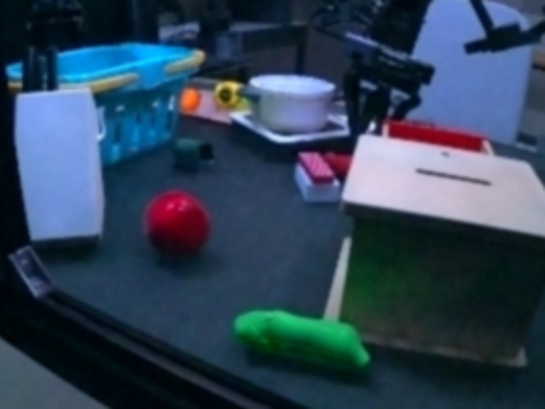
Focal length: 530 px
* **less depth (the blue basket seen at (163, 68) vs the wooden drawer box seen at (478, 259)):** wooden drawer box
* **distance from camera to the spot at pixel (51, 269) (cm):** 42.7
* **distance from camera to the spot at pixel (230, 351) (cm):** 34.8
* **the spot at pixel (216, 320)-to-spot at pixel (216, 208) depth gap (cm):** 17.4
* **depth difference (the spot at pixel (238, 243) farther than the spot at pixel (381, 348)) (cm):** 13.8
* **farthest of the spot at pixel (369, 98) and the long green vegetable seen at (273, 332):** spot at pixel (369, 98)
